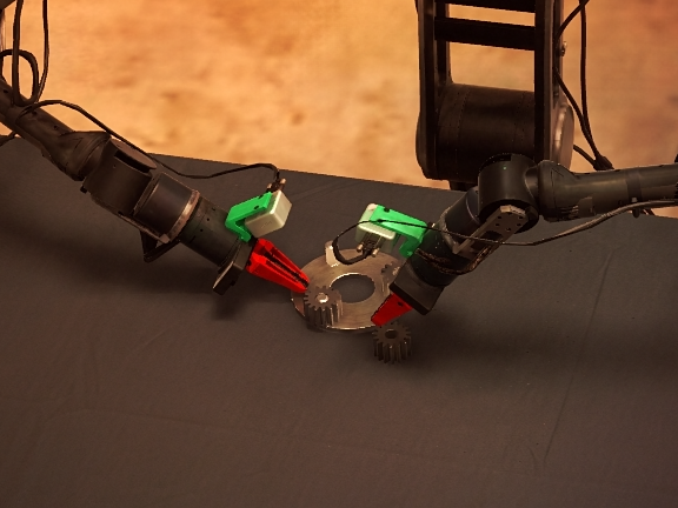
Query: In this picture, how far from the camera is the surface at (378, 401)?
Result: 3.25 meters.
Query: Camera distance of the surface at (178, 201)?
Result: 3.32 meters.
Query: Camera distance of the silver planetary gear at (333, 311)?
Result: 3.33 meters.
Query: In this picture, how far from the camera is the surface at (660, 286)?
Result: 3.36 meters.
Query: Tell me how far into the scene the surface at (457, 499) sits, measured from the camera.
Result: 3.13 meters.
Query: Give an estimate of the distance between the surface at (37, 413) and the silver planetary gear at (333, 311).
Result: 0.34 meters.
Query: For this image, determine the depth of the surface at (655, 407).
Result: 3.21 meters.
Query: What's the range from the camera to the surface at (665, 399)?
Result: 3.22 meters.
